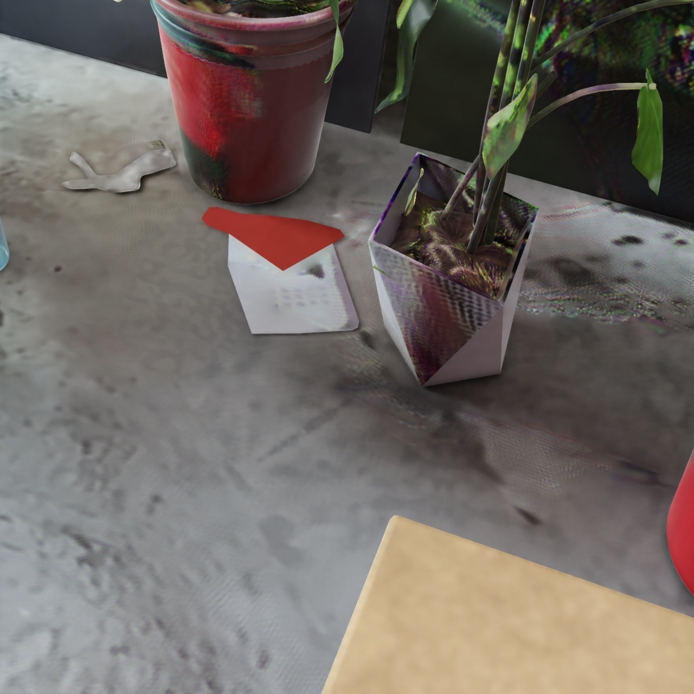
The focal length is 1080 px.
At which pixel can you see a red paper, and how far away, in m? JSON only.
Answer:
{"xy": [277, 242], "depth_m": 1.418}

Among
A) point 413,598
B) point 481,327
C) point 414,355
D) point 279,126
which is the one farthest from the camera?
point 279,126

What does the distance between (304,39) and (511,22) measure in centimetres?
33.3

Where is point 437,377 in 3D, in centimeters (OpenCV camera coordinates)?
(10.5, 3.5, 125.9)

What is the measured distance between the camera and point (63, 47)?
65.05 inches

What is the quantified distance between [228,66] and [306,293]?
292mm

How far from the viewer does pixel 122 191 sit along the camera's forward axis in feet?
4.79

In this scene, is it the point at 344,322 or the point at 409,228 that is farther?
the point at 344,322

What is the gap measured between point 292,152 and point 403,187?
24.5cm

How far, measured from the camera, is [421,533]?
0.79 m

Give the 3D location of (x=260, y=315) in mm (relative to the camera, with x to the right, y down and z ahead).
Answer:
(-107, -39, 1336)

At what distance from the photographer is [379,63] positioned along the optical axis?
1.50 meters

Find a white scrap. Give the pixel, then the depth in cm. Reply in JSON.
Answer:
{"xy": [116, 181], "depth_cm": 147.2}

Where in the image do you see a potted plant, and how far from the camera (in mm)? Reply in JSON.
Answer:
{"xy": [441, 329], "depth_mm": 1176}

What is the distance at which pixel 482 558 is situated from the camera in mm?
778

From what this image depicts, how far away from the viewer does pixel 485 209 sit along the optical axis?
3.679ft

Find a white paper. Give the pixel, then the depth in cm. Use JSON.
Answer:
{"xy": [272, 296], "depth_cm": 135.7}

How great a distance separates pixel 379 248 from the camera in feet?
3.71

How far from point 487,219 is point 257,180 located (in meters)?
0.40

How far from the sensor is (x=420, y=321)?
1186 mm

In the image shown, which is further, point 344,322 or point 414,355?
point 344,322
